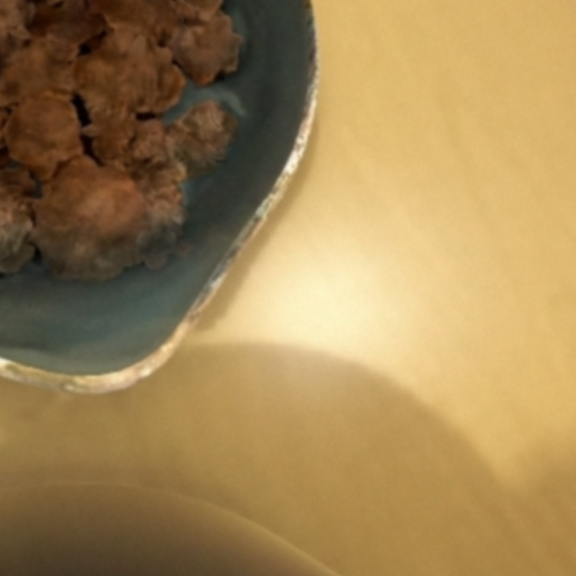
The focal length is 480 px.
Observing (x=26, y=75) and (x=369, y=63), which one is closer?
(x=26, y=75)

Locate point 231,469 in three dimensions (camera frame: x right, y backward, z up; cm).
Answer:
(-1.8, -14.4, -5.5)

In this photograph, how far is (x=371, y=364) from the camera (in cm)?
17.3

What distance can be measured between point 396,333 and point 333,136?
77 millimetres

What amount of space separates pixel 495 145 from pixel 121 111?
159 millimetres

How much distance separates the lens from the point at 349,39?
203 mm

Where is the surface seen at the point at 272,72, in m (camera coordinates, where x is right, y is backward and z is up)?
(-0.007, -0.157, 0.069)

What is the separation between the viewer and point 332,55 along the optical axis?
7.77 inches

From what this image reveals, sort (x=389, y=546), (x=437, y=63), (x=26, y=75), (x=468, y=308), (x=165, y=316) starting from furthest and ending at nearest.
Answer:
(x=437, y=63) → (x=468, y=308) → (x=389, y=546) → (x=26, y=75) → (x=165, y=316)

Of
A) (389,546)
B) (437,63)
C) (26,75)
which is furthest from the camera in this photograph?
(437,63)

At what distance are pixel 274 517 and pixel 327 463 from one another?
0.079 ft

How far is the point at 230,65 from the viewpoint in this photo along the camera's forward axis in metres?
0.159

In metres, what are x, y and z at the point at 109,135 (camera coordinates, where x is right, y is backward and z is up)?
(-0.051, -0.129, 0.043)

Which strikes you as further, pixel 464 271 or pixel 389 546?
pixel 464 271

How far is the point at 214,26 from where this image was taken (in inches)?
6.17

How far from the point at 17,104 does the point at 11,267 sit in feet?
0.158

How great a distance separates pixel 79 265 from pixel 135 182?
0.030 metres

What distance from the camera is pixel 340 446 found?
0.161 m

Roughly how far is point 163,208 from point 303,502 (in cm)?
9.9

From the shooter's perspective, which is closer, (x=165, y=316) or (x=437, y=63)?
(x=165, y=316)

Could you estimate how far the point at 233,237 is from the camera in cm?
12.3

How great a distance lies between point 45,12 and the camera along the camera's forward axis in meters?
0.130

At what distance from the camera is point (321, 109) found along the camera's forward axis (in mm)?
189
